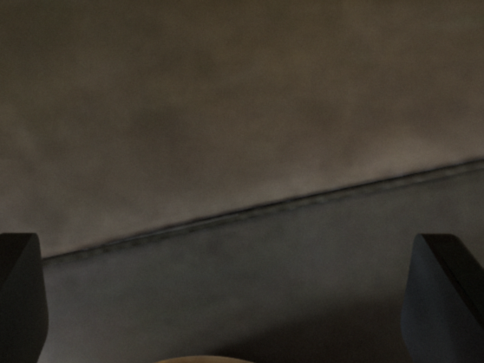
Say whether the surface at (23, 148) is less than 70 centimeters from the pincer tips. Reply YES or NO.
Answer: YES.
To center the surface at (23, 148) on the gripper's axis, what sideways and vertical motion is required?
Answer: Left by 12.5 centimeters, then down by 7.2 centimeters.
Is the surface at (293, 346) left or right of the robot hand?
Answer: Right.
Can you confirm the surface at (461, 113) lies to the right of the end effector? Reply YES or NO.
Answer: YES.
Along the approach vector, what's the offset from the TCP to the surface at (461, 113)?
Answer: 28.2 centimeters.
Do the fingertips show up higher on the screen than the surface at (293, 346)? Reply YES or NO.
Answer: YES.
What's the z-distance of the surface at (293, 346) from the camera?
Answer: 47.8 centimeters.
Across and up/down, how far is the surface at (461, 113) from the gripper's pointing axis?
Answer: Right by 15.9 centimeters, then down by 4.6 centimeters.
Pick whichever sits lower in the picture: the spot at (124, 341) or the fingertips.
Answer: The spot at (124, 341).
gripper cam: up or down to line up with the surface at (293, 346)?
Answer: Down.
